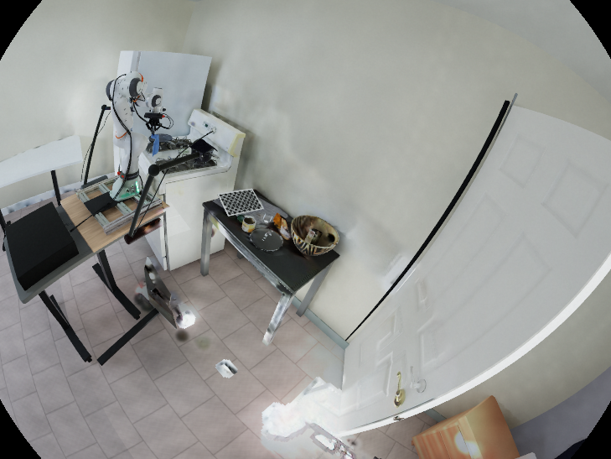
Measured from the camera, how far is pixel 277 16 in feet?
4.293

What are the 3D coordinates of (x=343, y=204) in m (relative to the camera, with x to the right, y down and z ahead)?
(0.235, -0.156, 1.482)

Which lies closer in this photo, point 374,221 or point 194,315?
point 374,221

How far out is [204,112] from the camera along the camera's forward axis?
1846 mm

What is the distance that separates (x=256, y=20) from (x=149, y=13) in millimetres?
1559

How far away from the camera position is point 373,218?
137.9 cm

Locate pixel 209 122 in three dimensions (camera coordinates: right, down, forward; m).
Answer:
(-0.791, -0.888, 1.753)

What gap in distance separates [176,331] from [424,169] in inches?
75.44

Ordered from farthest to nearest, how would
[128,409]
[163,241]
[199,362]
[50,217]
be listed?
[163,241], [199,362], [128,409], [50,217]

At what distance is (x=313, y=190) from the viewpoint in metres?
1.597

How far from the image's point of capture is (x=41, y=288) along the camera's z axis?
0.605 m

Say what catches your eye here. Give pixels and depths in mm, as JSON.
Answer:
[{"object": "calibration board", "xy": [240, 206], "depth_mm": 1632}, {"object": "round glass disc", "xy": [269, 239], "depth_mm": 1459}, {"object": "open door", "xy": [423, 263], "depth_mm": 1216}, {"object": "patterned bowl", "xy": [332, 237], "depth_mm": 1532}]

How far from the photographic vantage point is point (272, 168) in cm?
176.8

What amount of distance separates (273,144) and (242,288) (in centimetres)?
122.9

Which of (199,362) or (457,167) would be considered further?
(199,362)

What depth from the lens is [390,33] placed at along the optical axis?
0.948 metres

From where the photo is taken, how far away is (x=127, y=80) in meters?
0.812

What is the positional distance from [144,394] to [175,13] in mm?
3737
